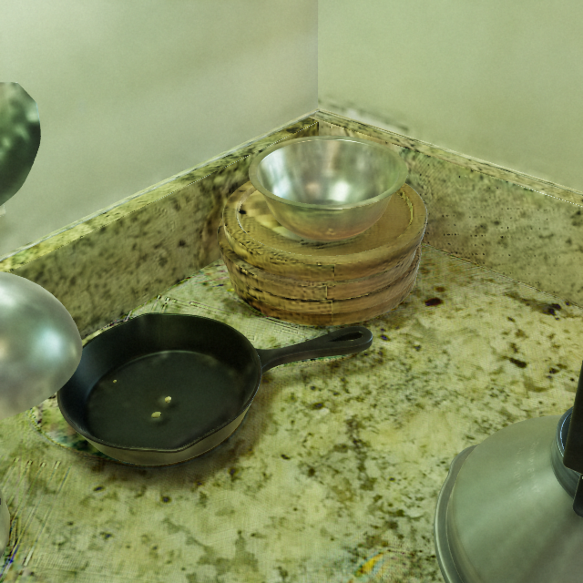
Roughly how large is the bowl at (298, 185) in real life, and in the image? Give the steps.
Actual size ≈ 12.2 cm
Opposite edges: (255, 188), (400, 188)
Apparent size = 400 - 255 = 145 px
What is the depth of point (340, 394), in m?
0.63
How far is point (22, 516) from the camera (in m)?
0.53
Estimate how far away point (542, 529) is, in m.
0.29
